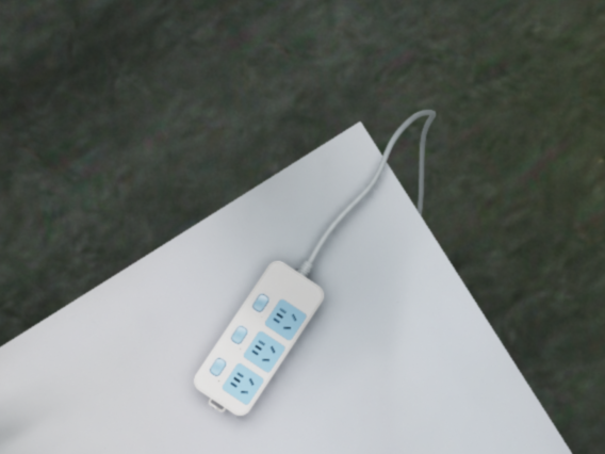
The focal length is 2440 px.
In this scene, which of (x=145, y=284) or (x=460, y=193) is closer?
(x=145, y=284)

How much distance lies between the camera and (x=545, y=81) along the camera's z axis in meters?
3.435

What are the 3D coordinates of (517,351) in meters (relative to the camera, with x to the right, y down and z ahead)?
(0.300, 0.173, 3.402)

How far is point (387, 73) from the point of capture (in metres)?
3.432

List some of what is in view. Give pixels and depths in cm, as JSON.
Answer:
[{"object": "white power strip", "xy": [277, 307], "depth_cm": 265.5}]

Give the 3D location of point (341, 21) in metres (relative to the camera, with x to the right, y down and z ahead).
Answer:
(0.055, -0.289, 3.437)

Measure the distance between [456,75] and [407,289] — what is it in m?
0.804

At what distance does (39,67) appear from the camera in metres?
3.424

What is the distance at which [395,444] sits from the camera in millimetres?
2674

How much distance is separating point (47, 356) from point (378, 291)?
37.0 centimetres

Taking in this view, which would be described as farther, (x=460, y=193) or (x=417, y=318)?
(x=460, y=193)

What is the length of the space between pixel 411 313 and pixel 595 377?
78.0 centimetres

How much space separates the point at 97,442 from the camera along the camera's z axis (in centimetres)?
266.8

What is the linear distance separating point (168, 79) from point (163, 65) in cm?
2.1

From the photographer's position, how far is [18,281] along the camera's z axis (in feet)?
11.150

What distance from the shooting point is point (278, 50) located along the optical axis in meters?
3.432

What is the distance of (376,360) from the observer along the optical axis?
2681mm
